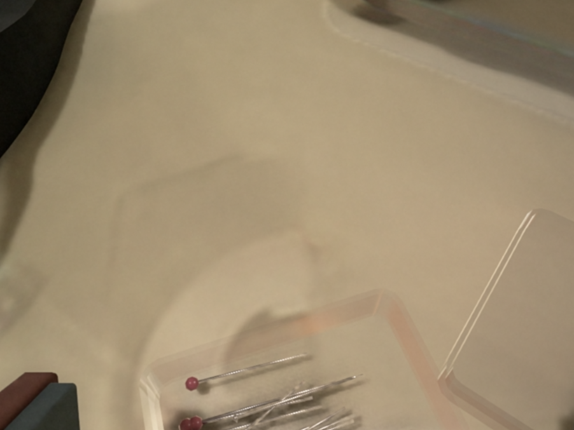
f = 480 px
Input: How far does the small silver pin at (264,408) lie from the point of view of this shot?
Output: Roughly 8.9 cm.
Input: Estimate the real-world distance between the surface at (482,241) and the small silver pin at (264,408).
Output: I'd say 6.4 cm.
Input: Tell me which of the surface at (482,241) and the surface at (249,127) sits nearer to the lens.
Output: The surface at (482,241).
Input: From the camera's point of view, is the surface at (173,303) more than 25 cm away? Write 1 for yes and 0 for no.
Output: 0
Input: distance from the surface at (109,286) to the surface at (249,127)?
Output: About 5.9 cm.
